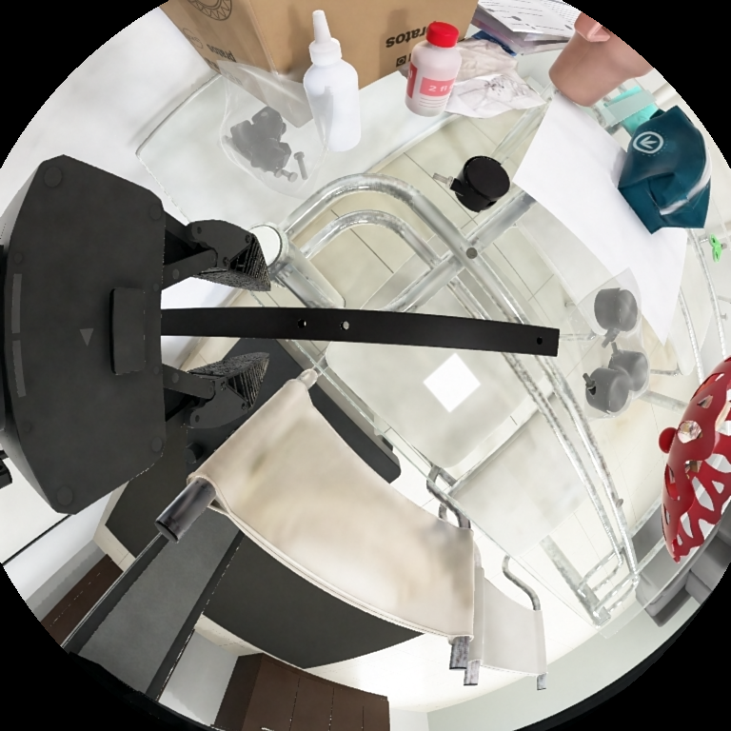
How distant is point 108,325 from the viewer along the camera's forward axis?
0.049 metres

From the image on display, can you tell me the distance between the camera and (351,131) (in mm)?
183

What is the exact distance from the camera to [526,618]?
386 millimetres

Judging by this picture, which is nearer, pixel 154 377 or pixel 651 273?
pixel 154 377

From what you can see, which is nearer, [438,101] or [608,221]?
[438,101]

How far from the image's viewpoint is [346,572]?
0.223 m

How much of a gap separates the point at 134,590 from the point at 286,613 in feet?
5.080

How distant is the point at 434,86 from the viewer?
0.503 feet

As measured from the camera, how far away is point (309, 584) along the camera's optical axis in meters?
1.185

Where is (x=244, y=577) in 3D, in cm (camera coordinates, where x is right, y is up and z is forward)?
(-68.1, -118.9, 119.5)

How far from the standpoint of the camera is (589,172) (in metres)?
0.202

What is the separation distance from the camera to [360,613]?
1223 millimetres

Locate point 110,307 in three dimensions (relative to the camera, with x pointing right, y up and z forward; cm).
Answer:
(-6.0, 1.4, 4.8)

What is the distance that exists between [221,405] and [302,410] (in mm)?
202

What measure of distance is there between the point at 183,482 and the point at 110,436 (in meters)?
1.438

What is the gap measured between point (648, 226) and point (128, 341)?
476 millimetres

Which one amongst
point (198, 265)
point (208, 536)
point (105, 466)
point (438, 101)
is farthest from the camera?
point (208, 536)
